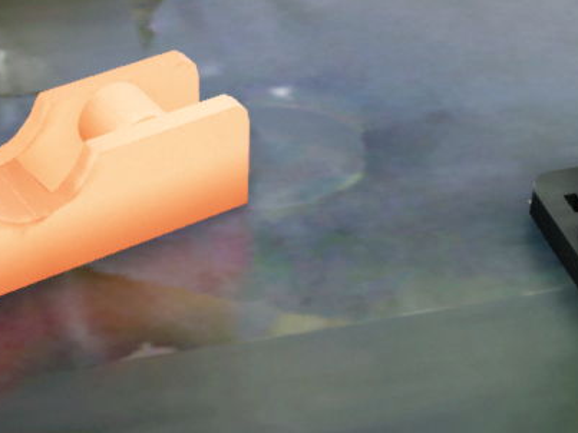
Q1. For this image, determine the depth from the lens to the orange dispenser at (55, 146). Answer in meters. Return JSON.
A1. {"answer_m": 0.484}

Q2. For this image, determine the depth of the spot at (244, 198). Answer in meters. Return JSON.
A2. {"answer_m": 0.500}

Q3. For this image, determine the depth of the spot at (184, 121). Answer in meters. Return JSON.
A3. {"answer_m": 0.469}

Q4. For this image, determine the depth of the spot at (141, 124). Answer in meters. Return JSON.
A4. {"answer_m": 0.468}

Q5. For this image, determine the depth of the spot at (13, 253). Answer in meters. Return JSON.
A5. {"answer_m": 0.457}

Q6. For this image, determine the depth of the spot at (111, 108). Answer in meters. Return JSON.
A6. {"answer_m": 0.474}

